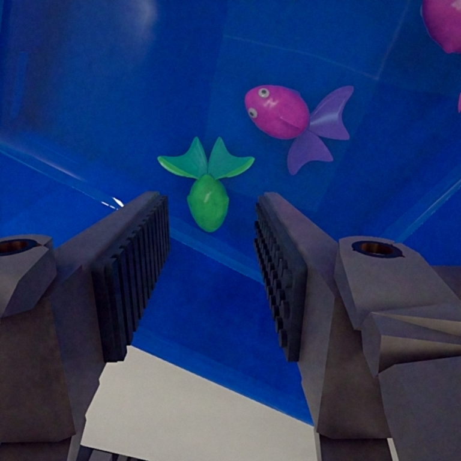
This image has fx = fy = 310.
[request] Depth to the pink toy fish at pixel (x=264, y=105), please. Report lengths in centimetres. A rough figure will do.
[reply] 10 centimeters
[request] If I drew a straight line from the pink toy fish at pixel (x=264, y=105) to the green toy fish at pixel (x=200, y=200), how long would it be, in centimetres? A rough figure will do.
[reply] 4 centimeters
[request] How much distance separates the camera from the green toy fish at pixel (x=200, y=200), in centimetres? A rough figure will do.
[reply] 12 centimeters
